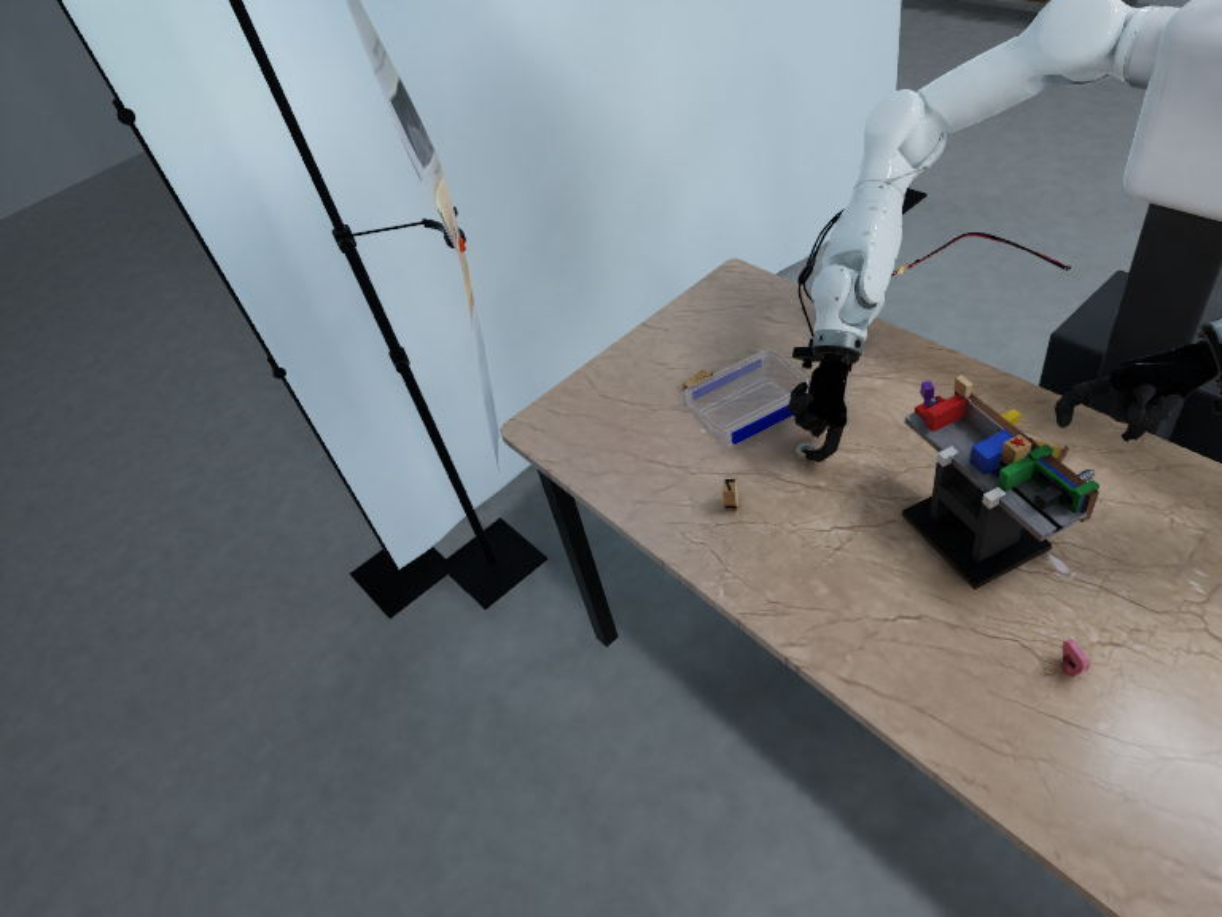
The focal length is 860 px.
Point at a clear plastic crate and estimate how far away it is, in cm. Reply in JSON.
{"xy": [759, 386], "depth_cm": 158.9}
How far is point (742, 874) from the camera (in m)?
1.72
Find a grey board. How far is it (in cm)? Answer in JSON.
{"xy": [961, 433], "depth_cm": 123.5}
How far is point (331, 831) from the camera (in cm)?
193.3
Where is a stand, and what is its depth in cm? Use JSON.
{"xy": [1001, 546], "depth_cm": 123.6}
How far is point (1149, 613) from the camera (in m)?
1.15
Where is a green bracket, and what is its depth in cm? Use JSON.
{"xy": [1023, 470], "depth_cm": 113.8}
